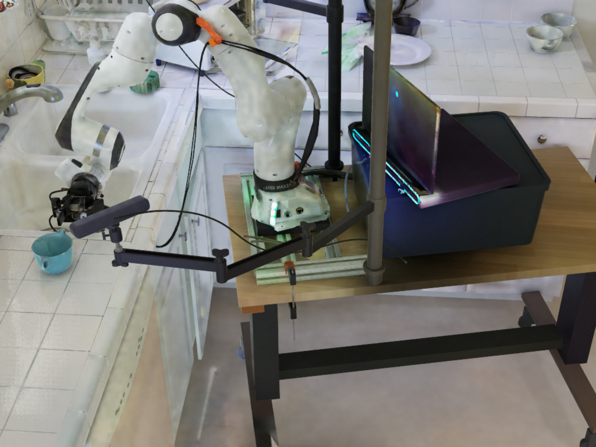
<question>Estimate the camera's range to point (210, 284).
a) 5.5 feet
b) 2.8 feet
c) 10.8 feet
d) 21.1 feet</question>
<answer>c) 10.8 feet</answer>
<question>is the cabinet door near (206, 277) nearer to camera compared to the laptop near (428, 158)
a) Yes
b) No</question>
<answer>b) No</answer>
<question>If I'm looking through this camera, how far away is the blue cup near (55, 258)?
a) 1.4 feet
b) 4.1 feet
c) 2.4 feet
d) 6.9 feet</question>
<answer>d) 6.9 feet</answer>
